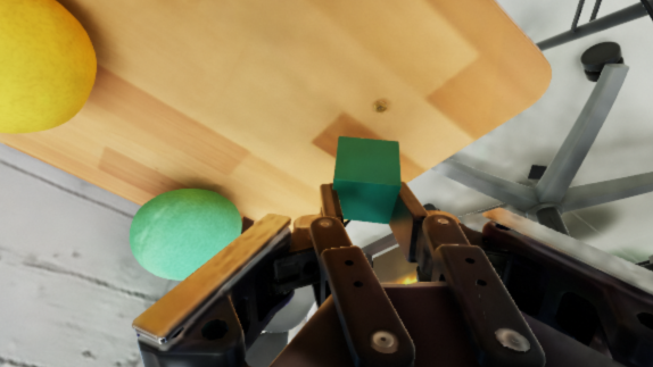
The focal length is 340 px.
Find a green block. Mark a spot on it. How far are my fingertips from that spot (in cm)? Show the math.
Where the fingertips would meet: at (361, 198), depth ≈ 16.9 cm
Green block: at (368, 181), depth ≈ 14.9 cm
Forward = object depth − fingertip depth = 14.9 − 16.9 = -2.0 cm
Right of the fingertips ≈ -0.1 cm
Down from the fingertips ≈ -0.8 cm
Straight-line distance = √(forward² + right² + down²) = √((-2.0)² + (-0.1)² + (-0.8)²) = 2.2 cm
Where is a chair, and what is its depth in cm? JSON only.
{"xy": [531, 202], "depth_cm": 84.3}
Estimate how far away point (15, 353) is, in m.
0.190
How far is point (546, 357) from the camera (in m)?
0.072
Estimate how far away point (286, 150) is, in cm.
20.8
